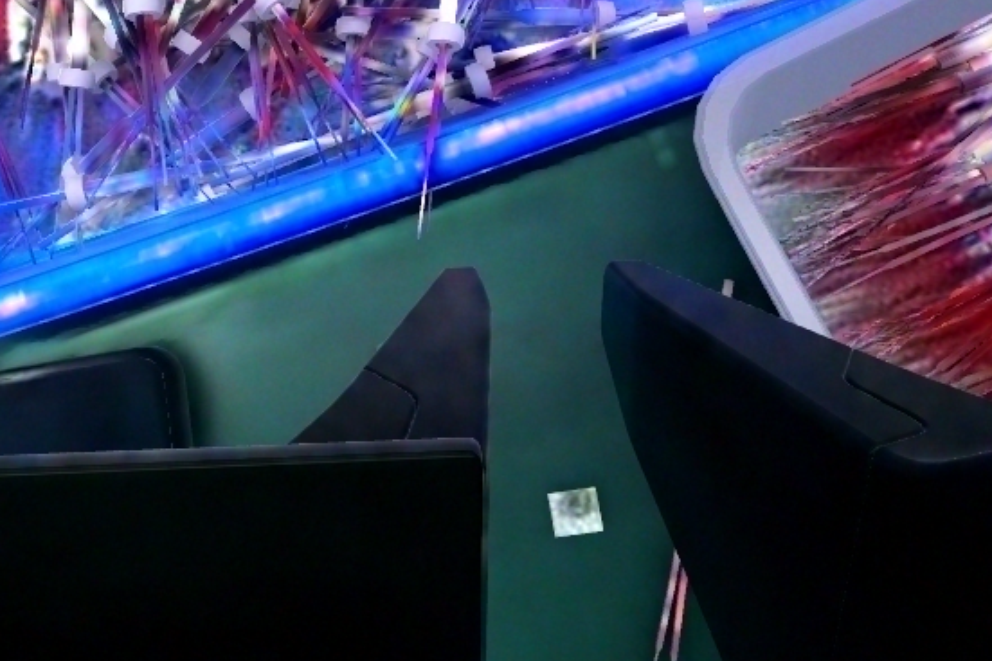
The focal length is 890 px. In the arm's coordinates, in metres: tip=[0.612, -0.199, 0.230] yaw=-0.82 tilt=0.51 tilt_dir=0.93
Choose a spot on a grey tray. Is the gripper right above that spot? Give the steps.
Grey tray: pixel (854, 35)
Going straight down, the gripper lands at: (503, 311)
Error right in the picture ≈ 0.073 m
Error up in the picture ≈ 0.053 m
Picture right, in the arm's axes = (cos(yaw), sin(yaw)) = (cos(-0.82), sin(-0.82)) = (0.682, -0.731)
Picture up, in the arm's axes = (-sin(yaw), cos(yaw)) = (0.731, 0.682)
Move = error right × picture right + error up × picture up = 0.073 × (0.682, -0.731) + 0.053 × (0.731, 0.682) = (0.089, -0.017) m
Goal = tip + move = (0.612, -0.199) + (0.089, -0.017) = (0.701, -0.216) m
Distance to move = √(0.089² + (-0.017)²) = 0.091 m
Lined up (within 0.02 m)? 0.091 ≥ 0.02, so no
